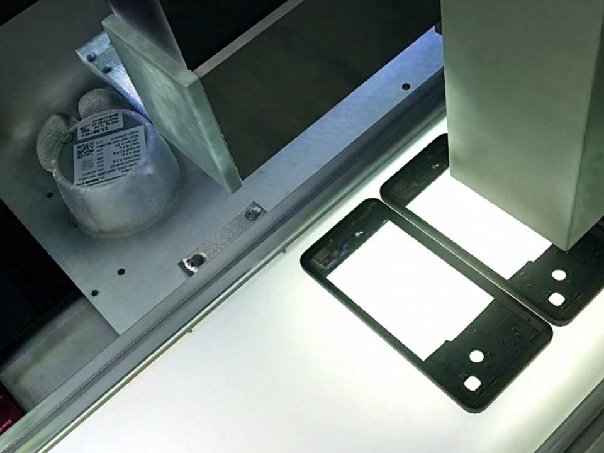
Depth estimate for the labeled rounded container located at (x=126, y=163), please. Answer in m.
0.70 metres

How far is the surface at (x=250, y=65) from me, looking through this camera (m)?
0.34 metres

Tell me the distance between the camera and the surface at (x=547, y=39). Answer in m.
0.34 metres

What's the camera's distance to the surface at (x=556, y=75) (m)?
0.35 metres

Is the surface at (x=481, y=61) further away from the camera than the surface at (x=136, y=185)? Answer yes or no.
No

Tell me which of the surface at (x=108, y=133) and the surface at (x=589, y=263) sits nearer to the lens.
The surface at (x=589, y=263)

